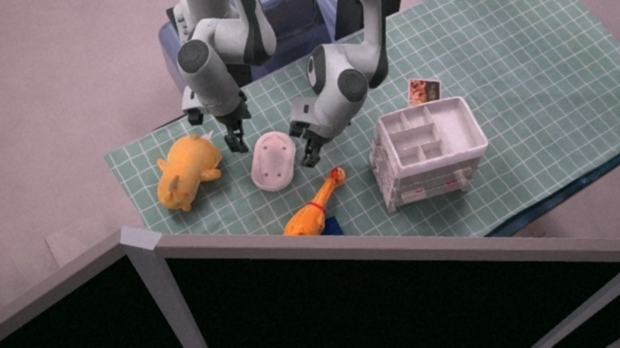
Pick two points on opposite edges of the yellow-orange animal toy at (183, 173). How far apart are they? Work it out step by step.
Physical span: about 18.2 cm
Edges: (160, 200), (211, 143)
Apparent span = sqrt((211 - 160)^2 + (200 - 143)^2) = 76 px
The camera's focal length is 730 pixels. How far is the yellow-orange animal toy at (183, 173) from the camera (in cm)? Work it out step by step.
Distance = focal length * physical span / apparent span = 730 * 18.2 / 76 = 174.8 cm
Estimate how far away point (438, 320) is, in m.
0.922
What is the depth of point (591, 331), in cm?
127.5
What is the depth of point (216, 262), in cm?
72.1
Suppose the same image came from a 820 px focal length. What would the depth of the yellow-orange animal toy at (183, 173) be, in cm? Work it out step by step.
Distance = focal length * physical span / apparent span = 820 * 18.2 / 76 = 196.4 cm
